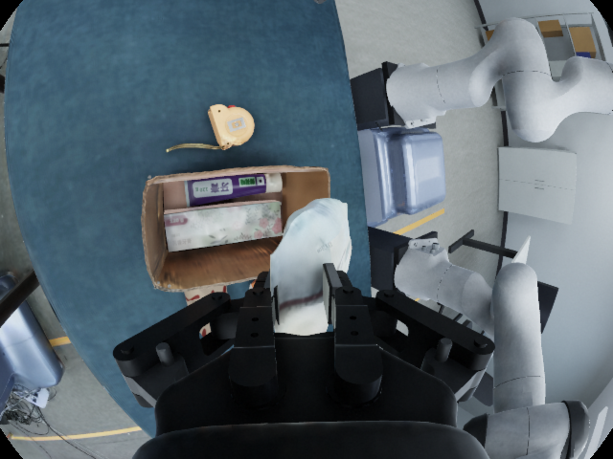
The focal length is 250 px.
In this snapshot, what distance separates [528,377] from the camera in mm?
259

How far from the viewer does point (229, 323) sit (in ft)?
0.337

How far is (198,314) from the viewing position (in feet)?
0.296

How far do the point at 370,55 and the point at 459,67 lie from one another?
1.308 m

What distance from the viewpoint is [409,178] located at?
24.26 inches

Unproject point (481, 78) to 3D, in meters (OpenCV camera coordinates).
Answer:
(0.344, -0.297, 0.348)

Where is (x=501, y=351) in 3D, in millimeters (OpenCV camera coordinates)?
(377, 236, 343)

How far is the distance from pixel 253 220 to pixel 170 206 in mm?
140

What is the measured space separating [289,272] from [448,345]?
8.4 cm

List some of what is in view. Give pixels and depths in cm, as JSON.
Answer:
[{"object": "yellow tape measure", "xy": [240, 126], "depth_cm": 37.0}]

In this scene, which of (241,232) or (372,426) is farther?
(241,232)

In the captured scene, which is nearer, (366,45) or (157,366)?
(157,366)

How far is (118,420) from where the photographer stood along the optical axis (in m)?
0.966

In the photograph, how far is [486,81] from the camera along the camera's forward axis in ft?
1.157

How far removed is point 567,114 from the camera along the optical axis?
0.803 feet

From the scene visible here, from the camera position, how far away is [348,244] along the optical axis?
0.693 ft

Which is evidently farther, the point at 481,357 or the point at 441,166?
the point at 441,166

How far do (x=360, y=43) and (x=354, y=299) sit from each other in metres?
1.780
